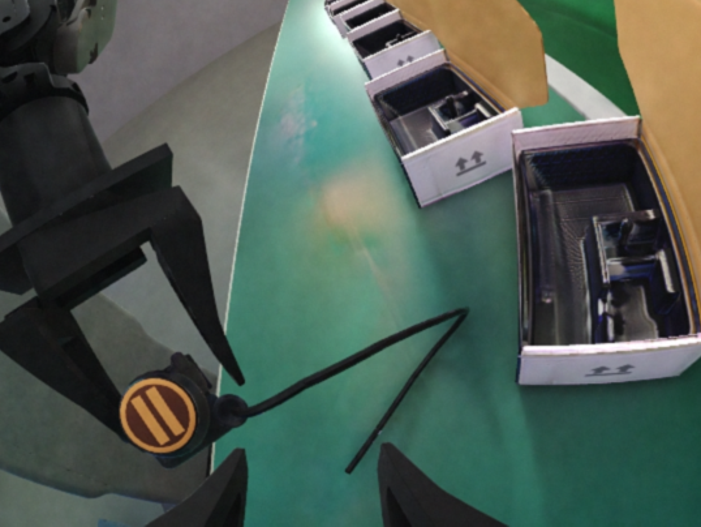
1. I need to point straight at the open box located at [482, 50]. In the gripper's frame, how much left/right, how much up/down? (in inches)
right 6.1, up 7.6
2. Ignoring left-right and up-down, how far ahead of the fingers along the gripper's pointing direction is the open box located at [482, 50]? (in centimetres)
20.1
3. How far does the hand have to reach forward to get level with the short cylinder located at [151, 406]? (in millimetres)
10
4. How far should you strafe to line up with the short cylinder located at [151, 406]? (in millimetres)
left 56
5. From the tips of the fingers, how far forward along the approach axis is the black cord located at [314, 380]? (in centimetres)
2.9
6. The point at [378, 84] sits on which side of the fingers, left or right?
right
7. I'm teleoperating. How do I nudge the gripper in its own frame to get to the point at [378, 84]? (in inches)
right 3.4, up 7.2, forward 13.4
